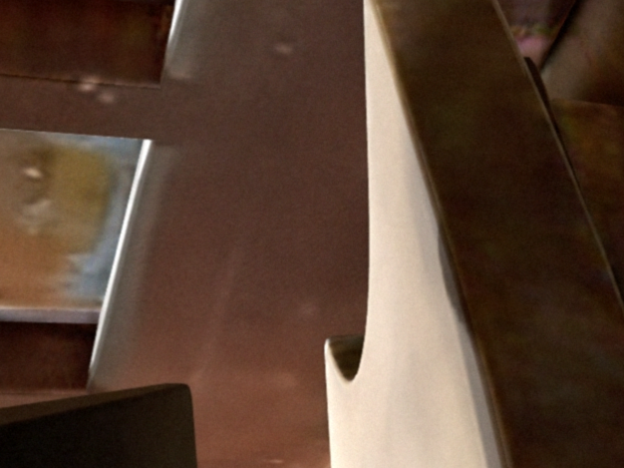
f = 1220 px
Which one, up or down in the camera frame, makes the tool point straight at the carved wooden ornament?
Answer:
Up.
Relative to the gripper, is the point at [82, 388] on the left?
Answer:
Yes.
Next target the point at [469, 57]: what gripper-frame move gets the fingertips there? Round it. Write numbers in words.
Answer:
Zero centimetres right, then three centimetres up, then three centimetres forward.
